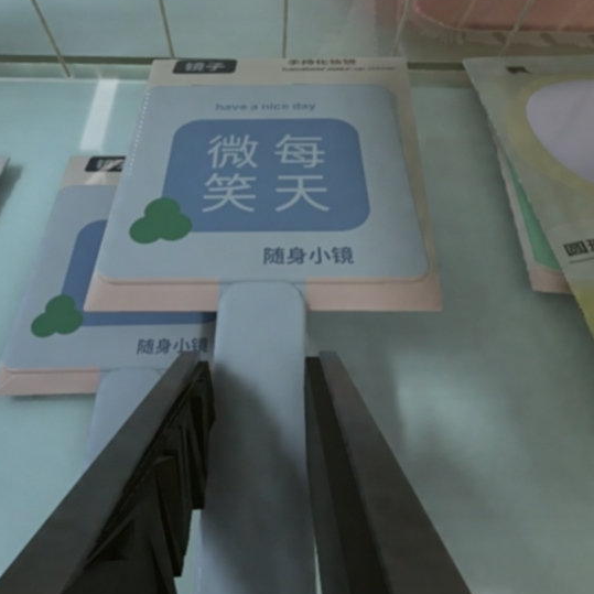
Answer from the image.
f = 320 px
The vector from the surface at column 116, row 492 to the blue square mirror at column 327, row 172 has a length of 98 mm.
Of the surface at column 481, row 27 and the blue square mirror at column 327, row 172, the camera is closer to the blue square mirror at column 327, row 172.
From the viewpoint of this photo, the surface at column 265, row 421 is 64 mm away.
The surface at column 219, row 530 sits 53 mm from the camera.
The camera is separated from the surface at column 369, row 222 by 95 mm.
